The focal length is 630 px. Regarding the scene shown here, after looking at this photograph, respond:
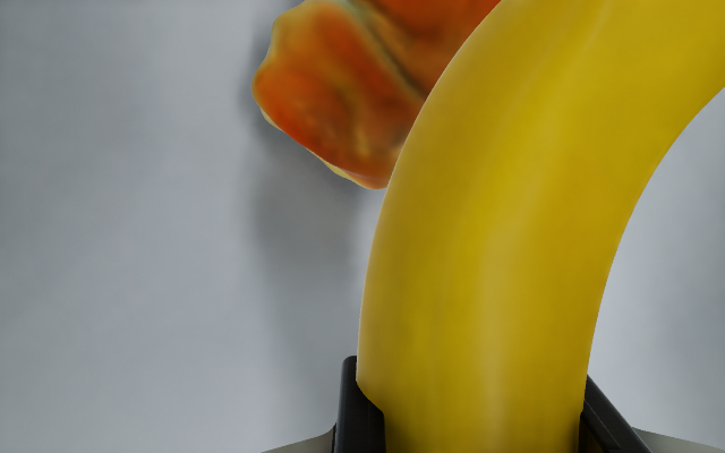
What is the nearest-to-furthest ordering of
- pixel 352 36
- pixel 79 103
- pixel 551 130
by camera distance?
pixel 551 130, pixel 352 36, pixel 79 103

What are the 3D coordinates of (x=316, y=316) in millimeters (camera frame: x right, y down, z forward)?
(-16, 32, 224)

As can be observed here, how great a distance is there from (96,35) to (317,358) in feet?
0.446

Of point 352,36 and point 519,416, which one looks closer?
point 519,416

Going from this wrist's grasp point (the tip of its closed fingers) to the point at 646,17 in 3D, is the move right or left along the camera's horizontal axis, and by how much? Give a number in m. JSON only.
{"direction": "right", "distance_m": 0.020}

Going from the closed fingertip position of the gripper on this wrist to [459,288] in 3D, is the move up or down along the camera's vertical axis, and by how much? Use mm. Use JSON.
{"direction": "up", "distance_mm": 24}

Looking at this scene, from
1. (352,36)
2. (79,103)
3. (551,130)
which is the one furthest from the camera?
(79,103)

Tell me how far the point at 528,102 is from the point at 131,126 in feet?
0.564

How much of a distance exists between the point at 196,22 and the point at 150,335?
111mm

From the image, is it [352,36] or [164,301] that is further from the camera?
[164,301]

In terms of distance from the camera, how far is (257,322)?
8.81 inches

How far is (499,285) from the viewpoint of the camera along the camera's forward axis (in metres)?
0.080

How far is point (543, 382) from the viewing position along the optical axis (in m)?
0.083

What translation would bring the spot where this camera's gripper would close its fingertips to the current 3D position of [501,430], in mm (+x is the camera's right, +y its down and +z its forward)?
(1, -5, -33)

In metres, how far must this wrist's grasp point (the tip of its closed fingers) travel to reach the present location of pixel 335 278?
0.112

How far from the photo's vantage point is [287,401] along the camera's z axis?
0.742 feet

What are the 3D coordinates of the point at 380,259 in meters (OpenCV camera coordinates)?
(0.003, 0.005, 0.093)

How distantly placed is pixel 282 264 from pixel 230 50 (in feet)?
0.251

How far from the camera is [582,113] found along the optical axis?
0.080 m

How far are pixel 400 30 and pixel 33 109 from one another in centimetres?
13.1

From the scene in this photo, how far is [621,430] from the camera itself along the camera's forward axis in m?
0.083

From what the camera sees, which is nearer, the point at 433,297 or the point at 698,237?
the point at 433,297

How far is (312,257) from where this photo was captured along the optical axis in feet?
0.730

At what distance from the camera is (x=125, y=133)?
0.715 ft

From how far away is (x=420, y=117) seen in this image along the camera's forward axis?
9.5 cm

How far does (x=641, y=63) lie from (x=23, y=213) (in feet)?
0.682

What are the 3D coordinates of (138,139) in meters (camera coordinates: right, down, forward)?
(-0.078, -0.030, 0.218)
